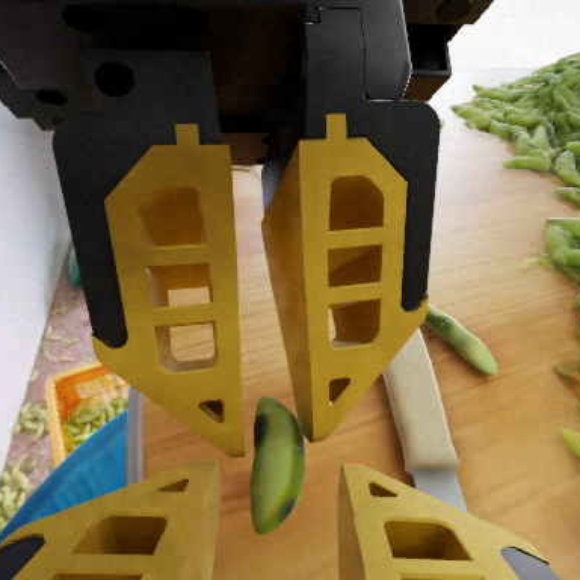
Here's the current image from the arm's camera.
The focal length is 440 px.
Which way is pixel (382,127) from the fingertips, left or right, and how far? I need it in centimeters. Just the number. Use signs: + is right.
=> 1.9
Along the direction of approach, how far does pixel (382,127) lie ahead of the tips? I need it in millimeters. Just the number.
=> 15
